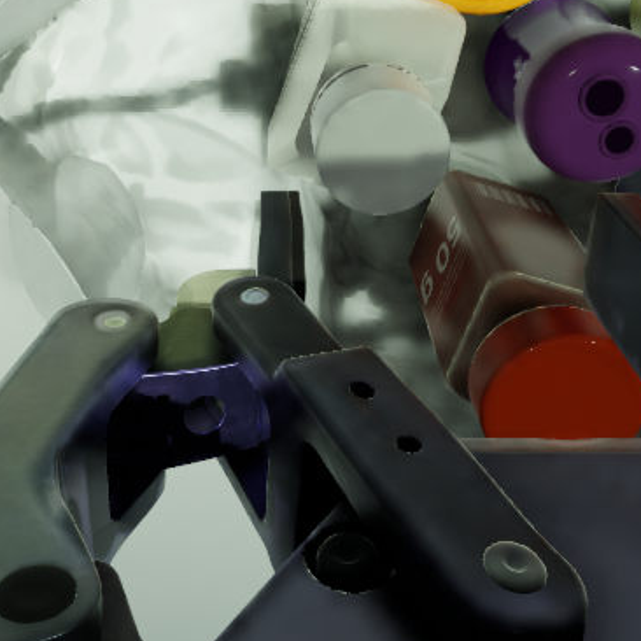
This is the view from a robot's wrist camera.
Question: What distance separates the brown bottle @ <526, 258> from the purple container @ <578, 130>?
Answer: ~1.5 inches

Question: How much distance lies between the surface at <570, 577> and the surface at <363, 25>, point to point?
Answer: Just about 6.3 inches.

Question: what is distance of the purple container @ <578, 130> to the camera
Answer: The depth is 9.7 inches.

Question: What's the spatial distance between the surface at <286, 596> and the surface at <626, 447>?
Answer: It comes to 1.7 inches.

Question: I'd like the distance from the camera to the surface at <570, 577>.
Answer: Looks like 3.0 inches.

Question: How much farther away does the brown bottle @ <526, 258> sit than the surface at <363, 25>?
Answer: Close to 2.1 inches.

